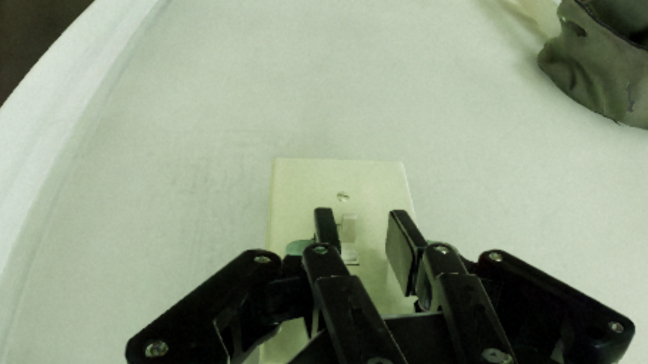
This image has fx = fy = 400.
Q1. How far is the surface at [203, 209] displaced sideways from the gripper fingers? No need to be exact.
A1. 3 inches to the left

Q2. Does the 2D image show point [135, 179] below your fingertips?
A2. no

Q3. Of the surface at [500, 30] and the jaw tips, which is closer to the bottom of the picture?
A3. the jaw tips

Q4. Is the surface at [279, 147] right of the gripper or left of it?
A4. left

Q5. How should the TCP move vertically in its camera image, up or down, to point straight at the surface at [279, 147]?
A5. up

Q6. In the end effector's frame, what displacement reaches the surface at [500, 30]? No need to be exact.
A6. 9 inches to the right, 5 inches up and 11 inches forward

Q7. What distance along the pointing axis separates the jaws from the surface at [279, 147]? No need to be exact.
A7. 3 inches

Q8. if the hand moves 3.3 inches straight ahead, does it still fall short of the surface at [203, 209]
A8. no

